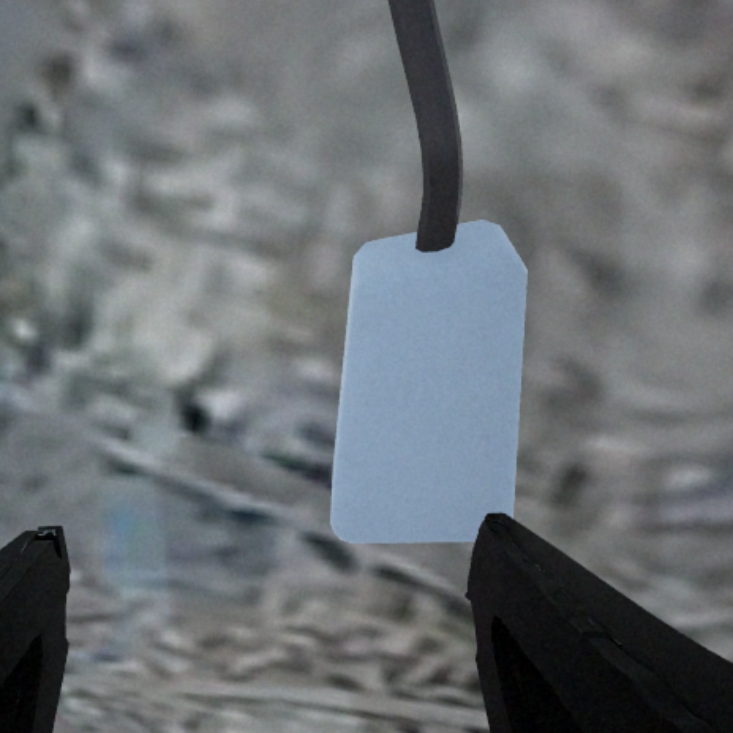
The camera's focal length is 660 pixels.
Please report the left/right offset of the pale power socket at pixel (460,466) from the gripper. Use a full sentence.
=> To be in line with the pale power socket, the fingertips should slide 1.4 inches to the right.
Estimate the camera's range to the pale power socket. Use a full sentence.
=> Along the camera's viewing axis, the pale power socket is 4.9 inches out.
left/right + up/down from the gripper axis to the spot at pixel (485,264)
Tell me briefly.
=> Move 1.4 inches to the right and 1.2 inches up.
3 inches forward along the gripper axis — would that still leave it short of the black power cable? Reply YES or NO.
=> NO.
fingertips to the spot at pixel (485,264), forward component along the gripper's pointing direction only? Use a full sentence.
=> Measured along the approach axis, the fingertips are short of the spot at pixel (485,264) by 1.2 inches.
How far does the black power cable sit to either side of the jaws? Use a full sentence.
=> The TCP must translate sideways to align with the black power cable, by 1.0 inches to the right.
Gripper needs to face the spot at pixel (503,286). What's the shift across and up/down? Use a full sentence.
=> Pointing the fingers straight at the spot at pixel (503,286) calls for a shift of 1.5 inches to the right and 1.1 inches up.
